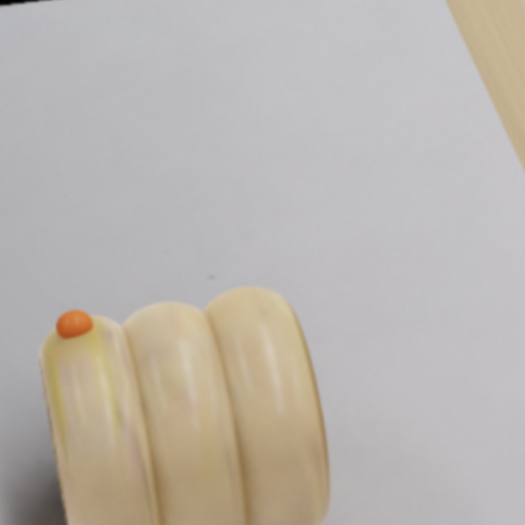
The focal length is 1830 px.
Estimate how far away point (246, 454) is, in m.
0.677
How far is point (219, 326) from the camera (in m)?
0.696
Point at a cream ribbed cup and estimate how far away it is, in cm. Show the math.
Location: (128, 428)
Endpoints: (54, 452), (322, 407)
Span in pixels = sqrt((322 - 54)^2 + (452 - 407)^2) = 272 px
True span: about 10.0 cm
Distance from the camera = focal length * true span / span in pixels = 1830 * 10.0 / 272 = 67.3 cm
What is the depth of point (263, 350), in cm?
68.2
